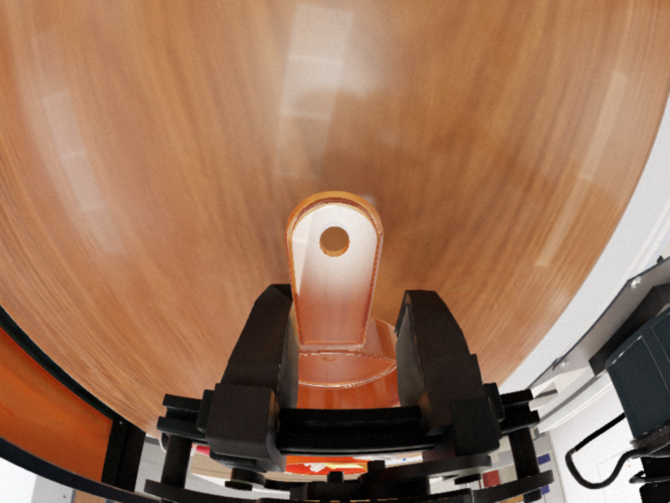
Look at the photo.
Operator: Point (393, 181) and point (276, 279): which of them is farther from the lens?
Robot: point (276, 279)
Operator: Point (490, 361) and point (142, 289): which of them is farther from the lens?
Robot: point (490, 361)
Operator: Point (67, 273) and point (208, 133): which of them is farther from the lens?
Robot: point (67, 273)
